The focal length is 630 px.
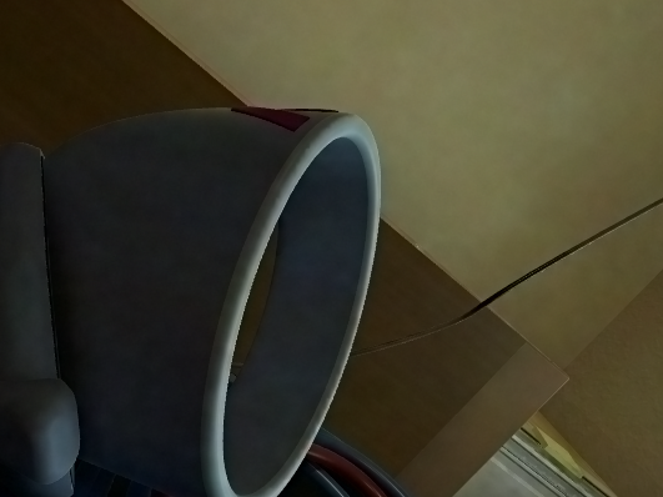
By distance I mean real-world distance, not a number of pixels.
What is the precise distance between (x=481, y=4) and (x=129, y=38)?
1.022 meters

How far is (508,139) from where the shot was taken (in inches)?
61.05

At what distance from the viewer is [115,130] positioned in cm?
11.4

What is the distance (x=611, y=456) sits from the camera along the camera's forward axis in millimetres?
1454

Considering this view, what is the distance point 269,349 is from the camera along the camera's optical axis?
173 millimetres

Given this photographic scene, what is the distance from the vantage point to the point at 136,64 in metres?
0.663

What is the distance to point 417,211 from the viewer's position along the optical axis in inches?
61.49

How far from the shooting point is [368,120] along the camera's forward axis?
4.870ft

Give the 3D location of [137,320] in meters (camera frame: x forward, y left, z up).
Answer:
(0.098, 0.031, -0.011)

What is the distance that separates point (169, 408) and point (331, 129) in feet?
0.186

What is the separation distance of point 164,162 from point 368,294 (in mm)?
675

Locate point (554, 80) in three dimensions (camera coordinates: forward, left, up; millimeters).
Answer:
(1531, -515, 391)

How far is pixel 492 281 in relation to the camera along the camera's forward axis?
1.643m

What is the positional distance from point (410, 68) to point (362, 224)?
1.373 meters

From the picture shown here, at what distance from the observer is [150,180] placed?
105mm

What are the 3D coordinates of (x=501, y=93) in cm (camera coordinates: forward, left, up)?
(151.8, -39.0, 36.2)

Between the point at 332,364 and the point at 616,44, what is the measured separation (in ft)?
5.216

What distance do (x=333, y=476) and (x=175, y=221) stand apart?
0.151 m
